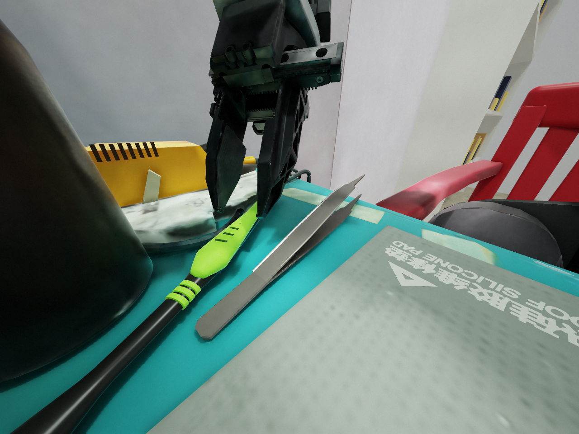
### What is the distance between the camera and the silver tweezers at pixel 279,261 in cm?
Approx. 8.5cm.

### Depth order question: does the red chair at pixel 557,108 come after the surface at 315,15 going away from the camera?
Yep.

### Can you measure the surface at 343,275 to the surface at 260,82 in cm?
Approx. 11.5cm.

